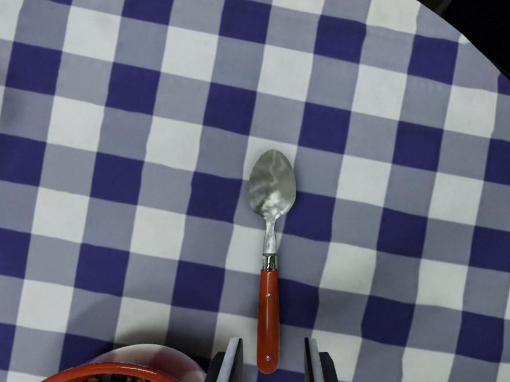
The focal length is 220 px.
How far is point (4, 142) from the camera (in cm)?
19.5
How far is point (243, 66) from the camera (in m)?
0.200
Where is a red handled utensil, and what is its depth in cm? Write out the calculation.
Pixel: (264, 199)
Endpoints: (271, 149), (271, 373)
Apparent size = 373 - 149 = 224 px
True size ≈ 19.0 cm
Depth = focal length * true size / apparent size = 220 * 19.0 / 224 = 18.7 cm
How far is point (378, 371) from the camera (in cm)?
20.2
